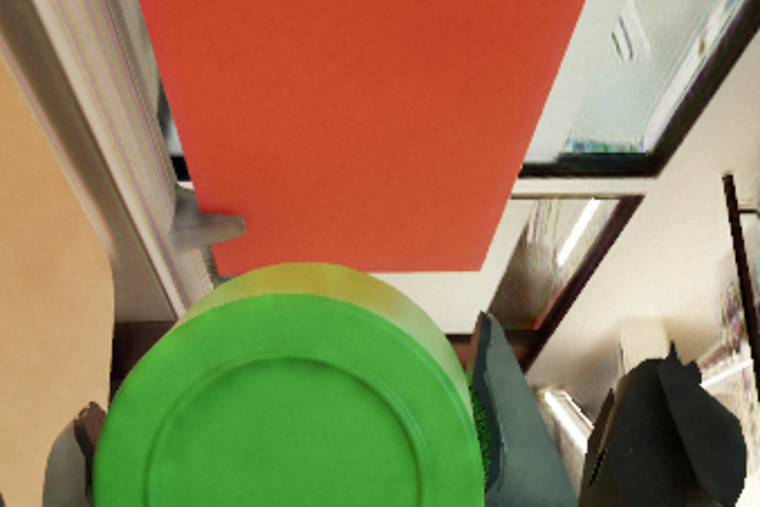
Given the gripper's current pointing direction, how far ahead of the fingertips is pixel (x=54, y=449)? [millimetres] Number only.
22
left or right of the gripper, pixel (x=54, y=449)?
left
